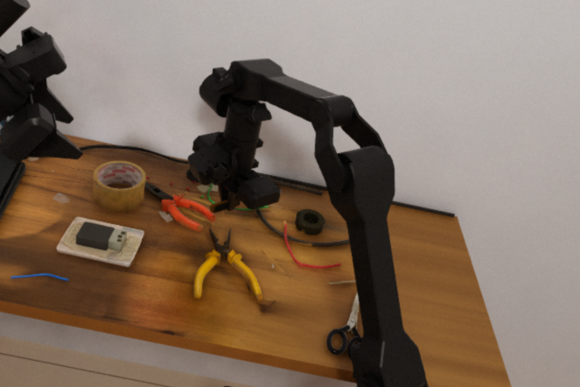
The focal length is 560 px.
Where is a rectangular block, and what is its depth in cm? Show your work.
Position in the image: (81, 229)
Opposite edges: (64, 233), (138, 249)
Size in the image = √((138 − 64)² + (249 − 233)²) = 76 px
True size ≈ 12.7 cm
Depth = focal length × true size ÷ size in the image = 560 × 12.7 ÷ 76 = 93.6 cm
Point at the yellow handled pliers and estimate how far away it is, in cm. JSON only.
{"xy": [231, 257], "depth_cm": 96.9}
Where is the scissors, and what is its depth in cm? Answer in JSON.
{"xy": [356, 334], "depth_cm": 89.5}
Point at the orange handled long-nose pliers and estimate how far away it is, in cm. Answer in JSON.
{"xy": [165, 201], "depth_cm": 105.4}
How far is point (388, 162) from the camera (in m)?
0.687
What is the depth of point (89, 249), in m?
0.939
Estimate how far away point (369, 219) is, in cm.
67.6
